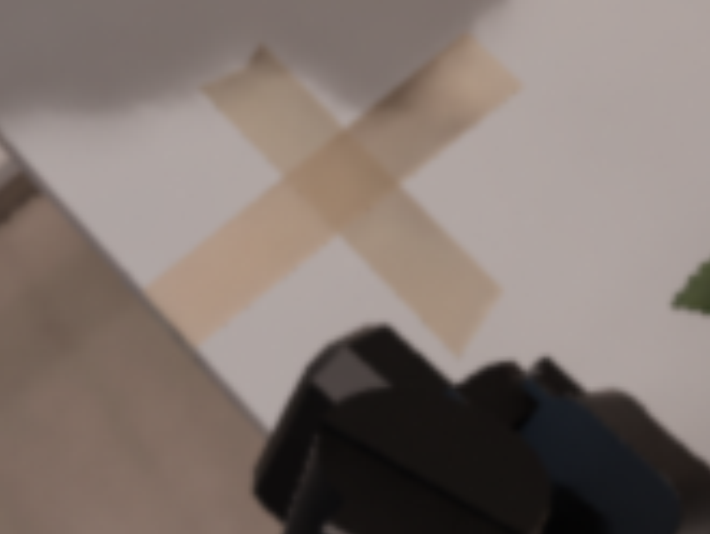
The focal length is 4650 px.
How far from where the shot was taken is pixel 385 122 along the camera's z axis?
4.561 ft

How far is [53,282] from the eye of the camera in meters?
2.184

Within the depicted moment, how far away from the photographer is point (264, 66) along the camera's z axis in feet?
4.592

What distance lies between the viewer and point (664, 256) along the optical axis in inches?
53.88

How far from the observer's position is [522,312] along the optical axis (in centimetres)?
136.4

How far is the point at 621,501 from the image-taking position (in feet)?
3.748

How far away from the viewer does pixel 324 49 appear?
4.597 ft

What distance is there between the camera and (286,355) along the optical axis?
1362mm

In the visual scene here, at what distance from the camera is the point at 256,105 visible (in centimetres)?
139.5
